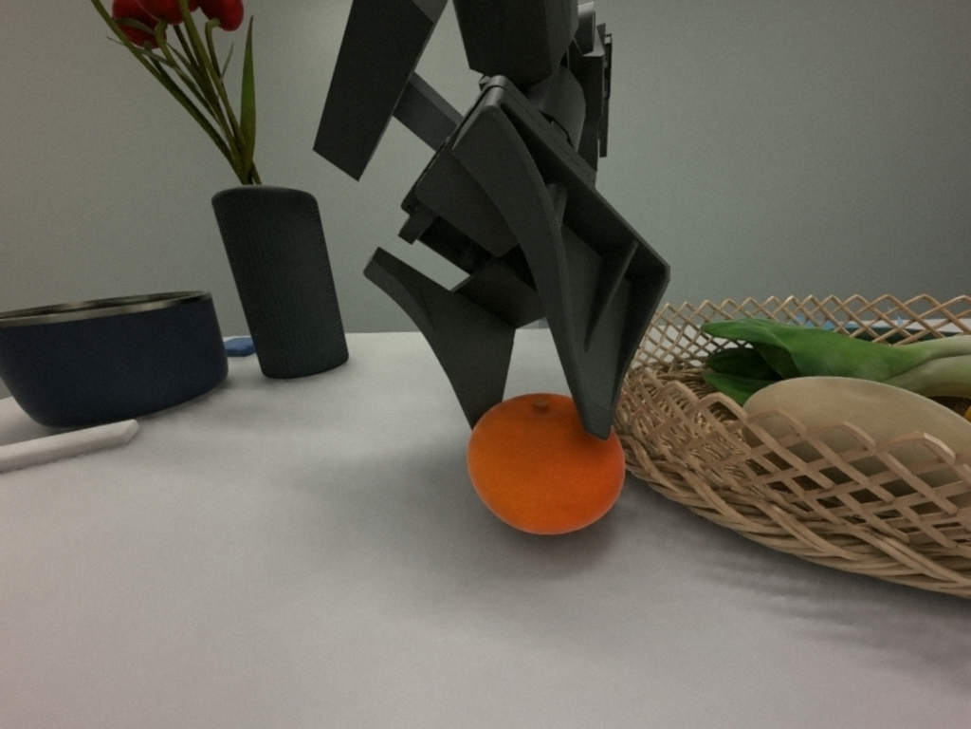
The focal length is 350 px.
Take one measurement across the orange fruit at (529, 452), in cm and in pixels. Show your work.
True size ≈ 6.6 cm
Edges: (481, 417), (607, 511)
Size in pixels = √((607 - 481)² + (511 - 417)²) = 157 px
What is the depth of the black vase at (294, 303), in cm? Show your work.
True size ≈ 19.0 cm
Edges: (259, 185), (315, 374)
Size in pixels = √((315 - 259)² + (374 - 185)²) = 197 px
Distance from the camera = focal length · true size / size in pixels = 350 · 19.0 / 197 = 33.8 cm
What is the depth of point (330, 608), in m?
0.132
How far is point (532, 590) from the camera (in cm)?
13.3
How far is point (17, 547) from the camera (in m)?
0.174
